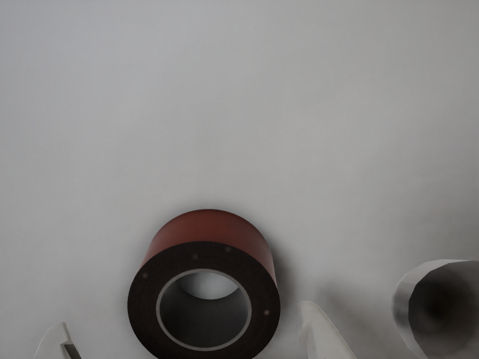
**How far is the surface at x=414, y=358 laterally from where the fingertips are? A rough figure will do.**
7 centimeters right.

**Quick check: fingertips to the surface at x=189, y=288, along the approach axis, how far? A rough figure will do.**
Approximately 2 centimeters.

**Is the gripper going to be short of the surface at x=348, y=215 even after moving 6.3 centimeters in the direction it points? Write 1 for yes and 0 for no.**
0

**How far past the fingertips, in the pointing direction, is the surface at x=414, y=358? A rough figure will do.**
Approximately 1 centimeter.

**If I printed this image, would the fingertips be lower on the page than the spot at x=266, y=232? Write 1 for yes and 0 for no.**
1.

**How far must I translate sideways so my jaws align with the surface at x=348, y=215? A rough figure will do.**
4 centimeters right.

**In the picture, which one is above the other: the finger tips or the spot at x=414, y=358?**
The finger tips appear above the spot at x=414, y=358 in the picture.

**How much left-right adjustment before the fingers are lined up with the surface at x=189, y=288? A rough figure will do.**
2 centimeters left.

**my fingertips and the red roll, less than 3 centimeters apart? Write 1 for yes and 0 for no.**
1

